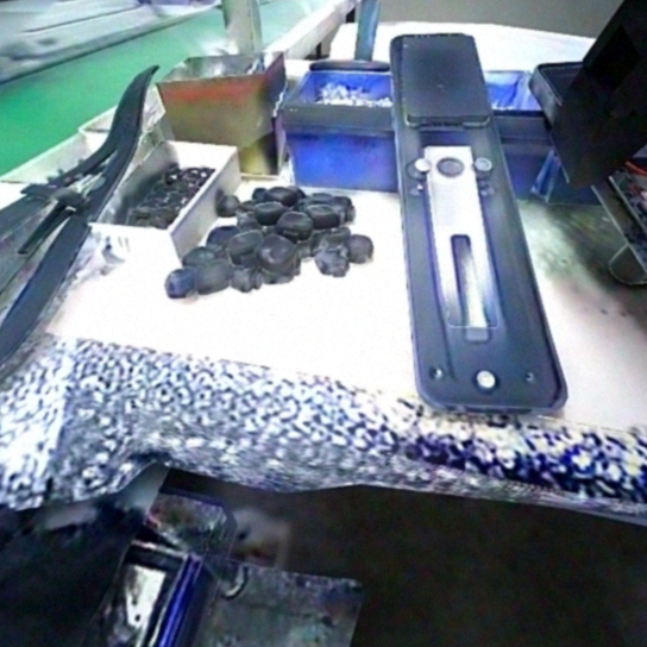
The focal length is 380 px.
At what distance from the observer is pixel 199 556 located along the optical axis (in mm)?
685

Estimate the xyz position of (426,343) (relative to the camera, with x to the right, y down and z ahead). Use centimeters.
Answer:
(5.9, 1.0, 22.2)

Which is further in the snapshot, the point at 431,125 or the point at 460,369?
the point at 431,125

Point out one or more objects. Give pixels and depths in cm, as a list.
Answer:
- dark back plate (460,252): 24.8 cm

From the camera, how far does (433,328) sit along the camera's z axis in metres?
0.226

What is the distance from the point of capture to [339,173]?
0.370m

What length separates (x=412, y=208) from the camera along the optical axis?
0.267 meters

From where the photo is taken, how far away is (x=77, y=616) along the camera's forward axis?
570 millimetres

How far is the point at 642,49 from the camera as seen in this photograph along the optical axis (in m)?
0.161

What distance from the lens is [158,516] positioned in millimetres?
730

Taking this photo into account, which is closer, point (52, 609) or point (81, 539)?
point (52, 609)

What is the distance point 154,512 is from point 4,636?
0.241m

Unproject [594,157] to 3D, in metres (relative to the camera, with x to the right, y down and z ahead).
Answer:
(0.148, -0.092, 0.208)

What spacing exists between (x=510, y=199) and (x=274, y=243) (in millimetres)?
166

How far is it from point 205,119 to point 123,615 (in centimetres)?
74.6

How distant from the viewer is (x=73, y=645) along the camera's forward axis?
55.3 cm

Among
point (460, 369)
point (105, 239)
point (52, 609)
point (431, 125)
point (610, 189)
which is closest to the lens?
point (460, 369)

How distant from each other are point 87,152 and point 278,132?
7.96 inches
